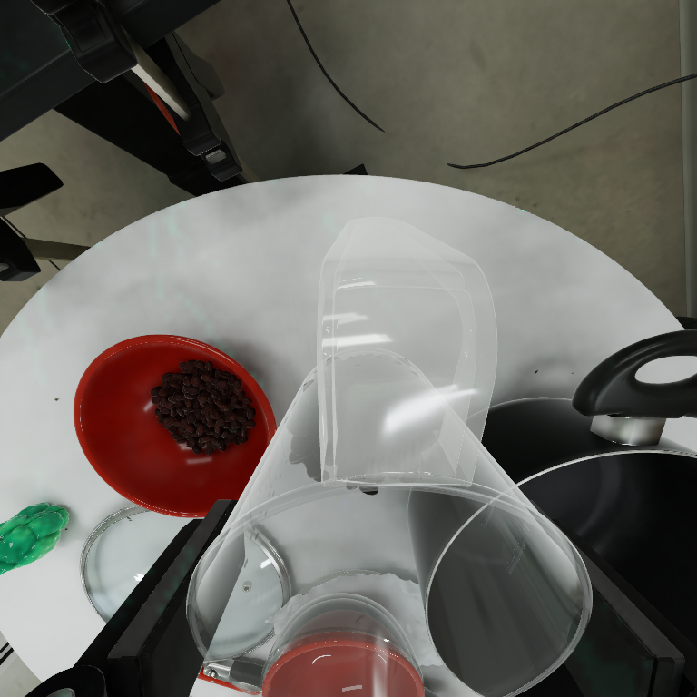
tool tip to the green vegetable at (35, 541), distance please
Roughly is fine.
0.40 m
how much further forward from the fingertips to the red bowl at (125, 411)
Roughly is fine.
0.15 m
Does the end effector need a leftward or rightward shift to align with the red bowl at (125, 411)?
left
